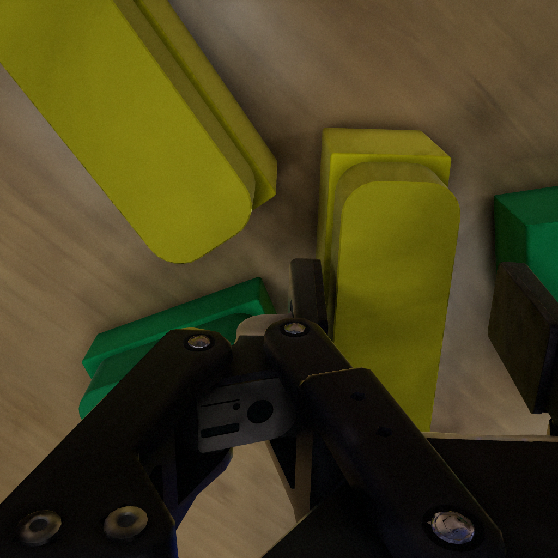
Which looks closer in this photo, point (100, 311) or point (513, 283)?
point (513, 283)

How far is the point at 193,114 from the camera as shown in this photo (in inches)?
5.56

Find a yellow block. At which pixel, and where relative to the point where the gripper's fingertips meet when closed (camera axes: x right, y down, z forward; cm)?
(174, 187), offset (-5.8, -2.5, -2.4)

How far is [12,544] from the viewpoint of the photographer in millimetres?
75

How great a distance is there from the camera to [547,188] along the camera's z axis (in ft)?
0.671

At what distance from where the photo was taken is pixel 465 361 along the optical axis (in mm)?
232

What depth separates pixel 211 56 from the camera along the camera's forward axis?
192mm

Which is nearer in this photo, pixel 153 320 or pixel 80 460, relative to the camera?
pixel 80 460

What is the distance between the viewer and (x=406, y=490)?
78 millimetres

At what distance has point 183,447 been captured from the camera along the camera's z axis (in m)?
0.122

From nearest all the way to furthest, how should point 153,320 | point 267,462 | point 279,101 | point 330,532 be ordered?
point 330,532 → point 279,101 → point 153,320 → point 267,462

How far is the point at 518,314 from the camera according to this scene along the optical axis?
0.151 metres

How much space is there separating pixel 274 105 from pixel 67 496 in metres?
0.143

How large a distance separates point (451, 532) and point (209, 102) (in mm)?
120

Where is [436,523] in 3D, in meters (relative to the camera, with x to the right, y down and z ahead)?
(0.018, 0.028, 0.073)

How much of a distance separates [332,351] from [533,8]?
0.433ft

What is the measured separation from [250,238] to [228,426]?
102mm

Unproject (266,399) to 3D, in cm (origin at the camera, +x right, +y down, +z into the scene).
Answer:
(-0.2, 2.3, 12.1)
